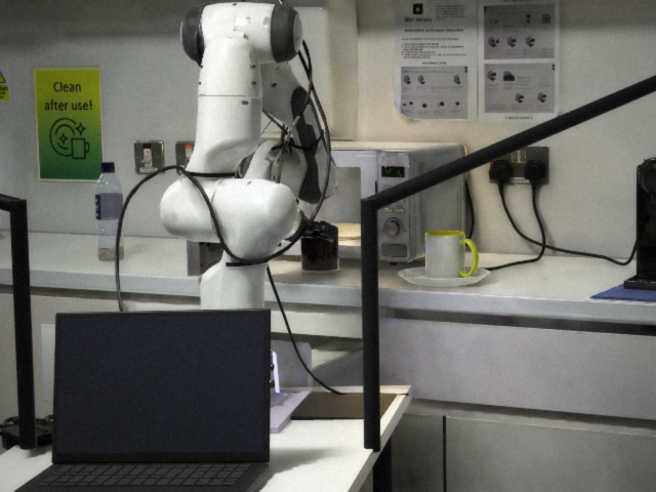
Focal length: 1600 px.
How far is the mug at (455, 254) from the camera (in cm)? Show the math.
Actual span ~ 11.0 cm
Edges: (425, 254), (478, 254)
Apparent span = 478 - 425 = 53 px
Depth = focal length * actual span / apparent span = 1600 * 11.0 / 53 = 332.1 cm
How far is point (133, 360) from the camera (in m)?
2.372
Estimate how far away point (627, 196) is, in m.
3.552
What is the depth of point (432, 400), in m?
3.197
